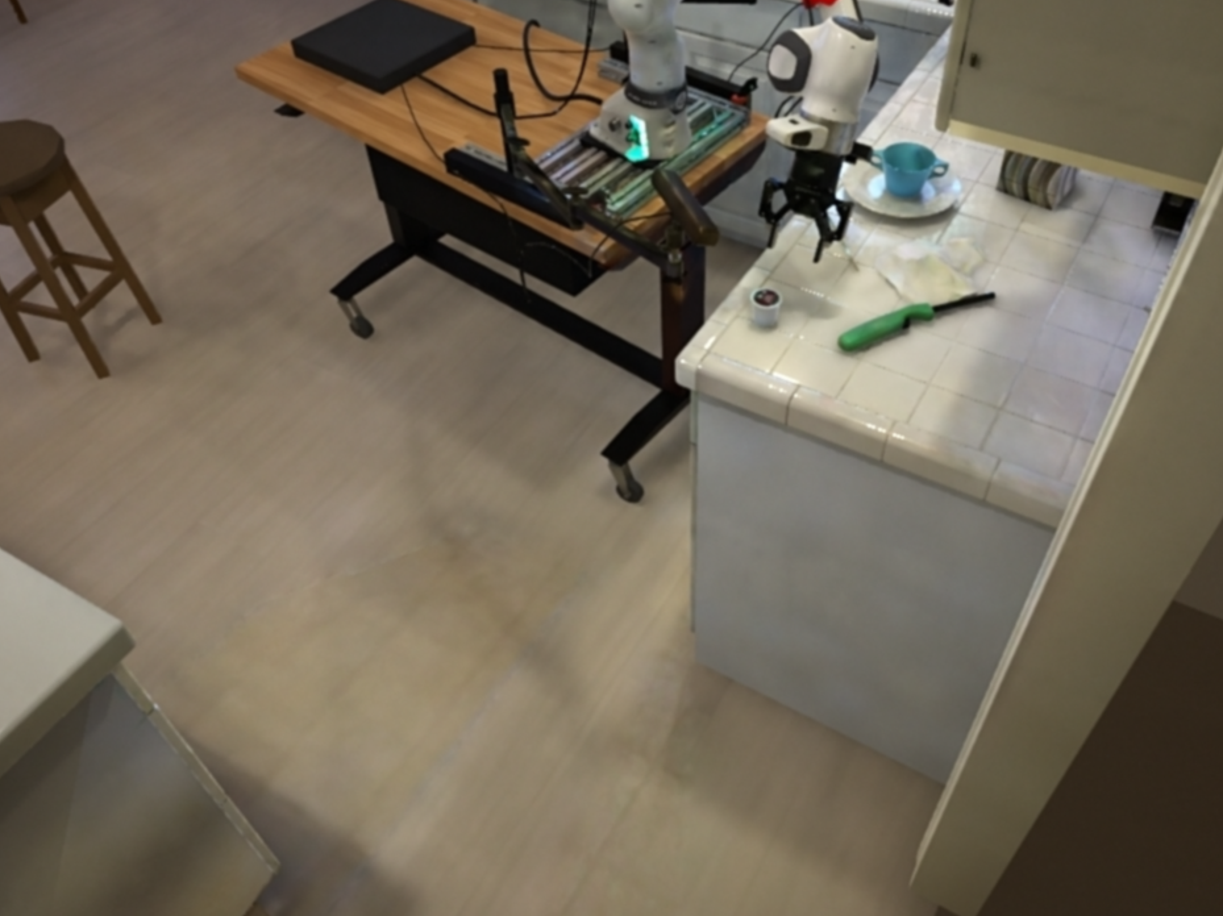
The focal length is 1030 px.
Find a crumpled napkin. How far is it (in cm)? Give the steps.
Pixel: (915, 262)
Opposite edges: (882, 274), (974, 270)
Span in the image = sqrt((974 - 882)**2 + (274 - 270)**2) = 92 px
Real span ~ 15.7 cm
Depth = focal length * real span / span in the image = 1030 * 15.7 / 92 = 175.8 cm
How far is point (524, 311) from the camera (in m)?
2.851
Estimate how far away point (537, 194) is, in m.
2.051
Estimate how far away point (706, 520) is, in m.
1.905
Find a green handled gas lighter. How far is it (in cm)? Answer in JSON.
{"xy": [873, 330], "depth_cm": 160.9}
